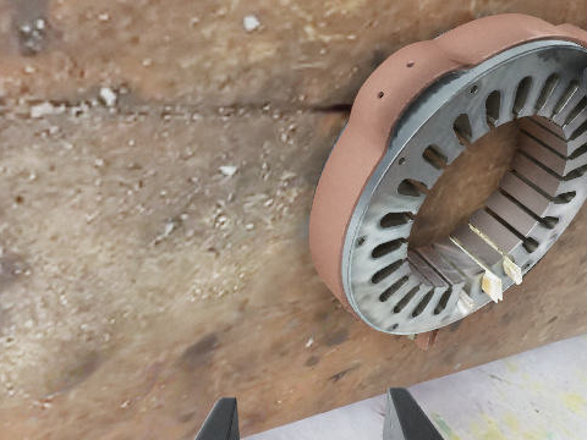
The range from the camera to the slot insulator @ [488, 282] is 12.0 inches.
Looking through the camera, pixel [564, 427] is about 20.7 inches away.
In this image, the depth of pixel [431, 408] is roughly 19.7 inches.
Looking at the stator core @ [549, 65] and pixel [336, 350], the camera sits closer to the stator core @ [549, 65].
Measured from the camera, the farther of pixel [33, 401] and pixel [21, 11] is pixel [33, 401].
The photo places pixel [34, 335] at a depth of 8.8 inches.
